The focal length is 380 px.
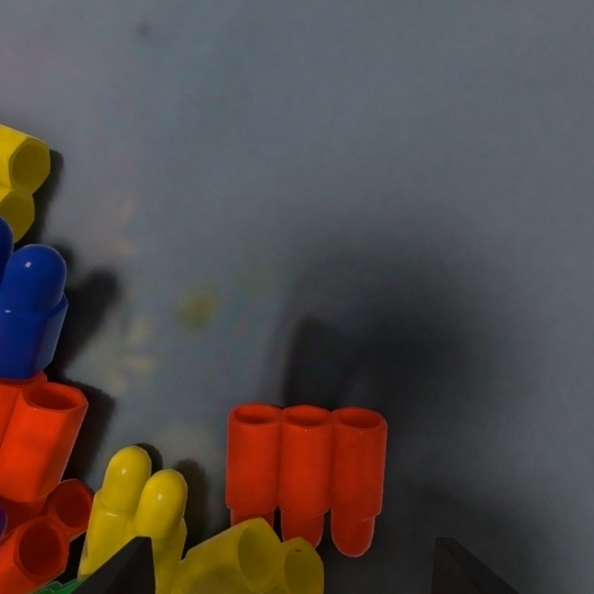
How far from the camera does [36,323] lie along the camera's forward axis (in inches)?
3.42

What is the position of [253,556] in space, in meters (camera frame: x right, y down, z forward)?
(-0.012, 0.067, 0.100)

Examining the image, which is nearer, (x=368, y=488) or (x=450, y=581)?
(x=450, y=581)

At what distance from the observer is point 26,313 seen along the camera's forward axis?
0.085 m

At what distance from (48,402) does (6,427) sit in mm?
10

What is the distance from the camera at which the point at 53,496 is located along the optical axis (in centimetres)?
10.2

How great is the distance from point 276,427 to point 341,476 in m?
0.021

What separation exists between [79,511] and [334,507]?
75 millimetres

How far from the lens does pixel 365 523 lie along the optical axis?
0.102 m

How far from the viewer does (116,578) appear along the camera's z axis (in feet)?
0.191

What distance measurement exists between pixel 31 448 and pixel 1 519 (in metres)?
0.016

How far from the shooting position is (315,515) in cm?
10.1

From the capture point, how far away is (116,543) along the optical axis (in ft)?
0.332

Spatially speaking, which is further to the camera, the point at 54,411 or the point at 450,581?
the point at 54,411

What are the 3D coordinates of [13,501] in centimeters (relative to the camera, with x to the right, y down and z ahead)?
(-6.9, 5.0, 9.3)

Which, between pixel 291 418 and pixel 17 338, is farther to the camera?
pixel 291 418

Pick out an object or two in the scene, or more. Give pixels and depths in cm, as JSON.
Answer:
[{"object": "red-orange block", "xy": [299, 475], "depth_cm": 9.9}, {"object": "yellow block", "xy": [267, 573], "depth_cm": 9.4}]

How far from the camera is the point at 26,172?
101 millimetres
